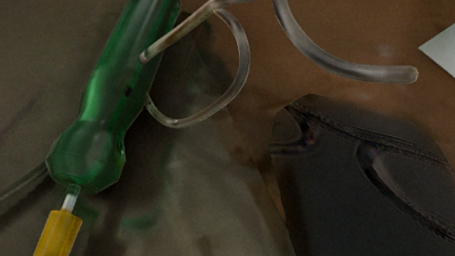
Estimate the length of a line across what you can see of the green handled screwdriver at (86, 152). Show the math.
Actual size ~ 2.4 cm
Edge pixels: (57, 138), (121, 170)
Apparent size = sqrt((121 - 57)**2 + (170 - 138)**2) = 72 px
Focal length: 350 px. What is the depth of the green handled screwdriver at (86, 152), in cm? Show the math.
Distance from the camera = focal length * actual size / apparent size = 350 * 2.4 / 72 = 11.7 cm
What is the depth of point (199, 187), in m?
0.141
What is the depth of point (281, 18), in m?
0.091
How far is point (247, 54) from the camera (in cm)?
10.6
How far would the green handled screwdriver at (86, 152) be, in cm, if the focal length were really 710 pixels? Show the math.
Distance from the camera = focal length * actual size / apparent size = 710 * 2.4 / 72 = 23.7 cm
